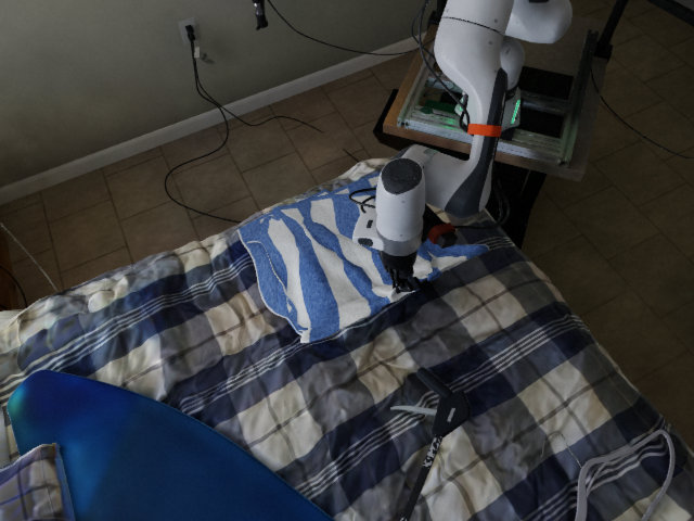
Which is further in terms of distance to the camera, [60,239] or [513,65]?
[60,239]

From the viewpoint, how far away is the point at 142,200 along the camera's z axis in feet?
7.873

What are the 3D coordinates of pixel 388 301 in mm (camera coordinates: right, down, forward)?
(92, 90, 1129)

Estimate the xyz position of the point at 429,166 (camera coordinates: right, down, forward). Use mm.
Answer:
(147, -166, 906)

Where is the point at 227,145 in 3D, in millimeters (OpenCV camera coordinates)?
(-599, -571, 2555)

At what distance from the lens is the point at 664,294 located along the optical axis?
2047mm

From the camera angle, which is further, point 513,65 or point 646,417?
point 513,65

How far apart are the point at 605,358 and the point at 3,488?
4.442ft

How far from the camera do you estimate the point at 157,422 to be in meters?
1.152

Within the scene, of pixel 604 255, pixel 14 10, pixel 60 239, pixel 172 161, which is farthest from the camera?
pixel 172 161

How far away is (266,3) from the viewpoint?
2.265 m

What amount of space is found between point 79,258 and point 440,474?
6.091 ft

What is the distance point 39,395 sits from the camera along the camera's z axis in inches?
47.36

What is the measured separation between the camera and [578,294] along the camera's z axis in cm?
206.2

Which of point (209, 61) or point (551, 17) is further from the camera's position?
point (209, 61)

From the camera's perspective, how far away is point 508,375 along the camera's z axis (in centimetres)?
118.6

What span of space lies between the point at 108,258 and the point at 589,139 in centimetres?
193.2

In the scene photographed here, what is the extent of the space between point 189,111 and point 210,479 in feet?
6.315

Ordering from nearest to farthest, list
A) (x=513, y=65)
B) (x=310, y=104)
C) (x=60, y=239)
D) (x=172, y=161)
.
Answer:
(x=513, y=65) < (x=60, y=239) < (x=172, y=161) < (x=310, y=104)

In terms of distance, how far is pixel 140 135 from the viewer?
249.0 centimetres

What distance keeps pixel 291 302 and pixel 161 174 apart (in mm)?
1499

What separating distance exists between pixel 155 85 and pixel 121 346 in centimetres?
148.0

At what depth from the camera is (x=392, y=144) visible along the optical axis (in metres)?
1.636
